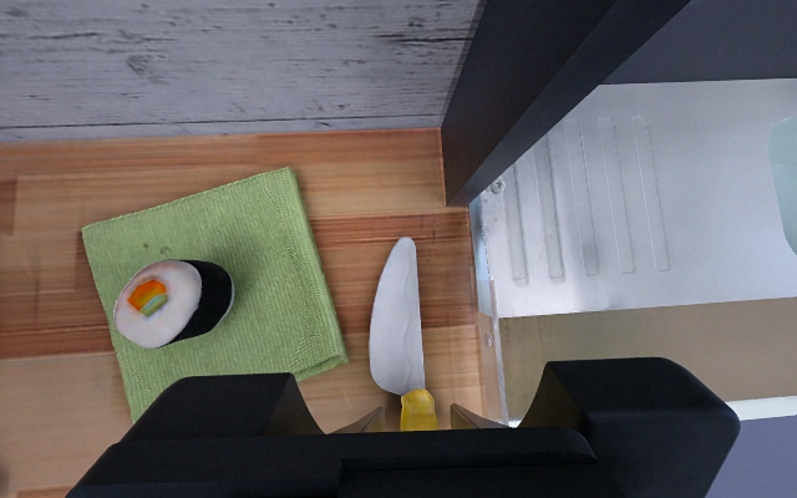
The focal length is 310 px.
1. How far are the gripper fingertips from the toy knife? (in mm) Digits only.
39
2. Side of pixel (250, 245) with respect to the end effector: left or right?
left
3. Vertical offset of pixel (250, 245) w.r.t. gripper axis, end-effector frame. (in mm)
up by 69
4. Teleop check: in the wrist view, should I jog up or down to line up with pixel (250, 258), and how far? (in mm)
up by 64
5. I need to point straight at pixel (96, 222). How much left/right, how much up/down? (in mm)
left by 158; up by 81
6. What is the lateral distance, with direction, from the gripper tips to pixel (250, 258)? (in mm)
left by 82
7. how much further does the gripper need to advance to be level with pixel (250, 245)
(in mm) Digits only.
38
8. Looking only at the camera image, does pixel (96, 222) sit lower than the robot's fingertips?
no
